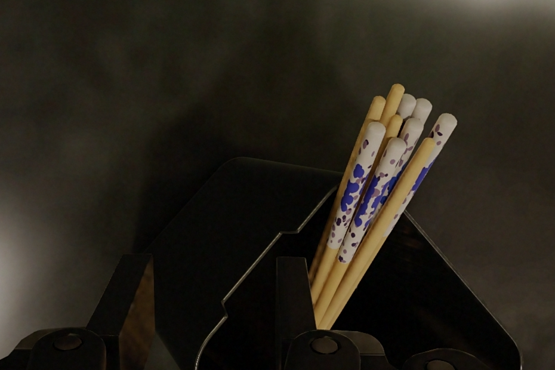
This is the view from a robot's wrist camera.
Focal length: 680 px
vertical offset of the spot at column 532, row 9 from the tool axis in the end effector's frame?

It's 4.5 centimetres up.

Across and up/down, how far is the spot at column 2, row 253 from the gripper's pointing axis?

The alignment correction needed for the spot at column 2, row 253 in the tool frame is 11.8 centimetres left and 6.3 centimetres down.

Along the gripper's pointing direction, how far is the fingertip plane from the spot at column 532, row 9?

About 33.3 centimetres along the axis.

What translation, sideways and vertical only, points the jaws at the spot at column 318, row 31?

Move 4.2 centimetres right and 3.7 centimetres up to align with the spot at column 318, row 31.

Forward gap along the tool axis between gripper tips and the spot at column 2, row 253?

The spot at column 2, row 253 is 16.2 centimetres ahead.

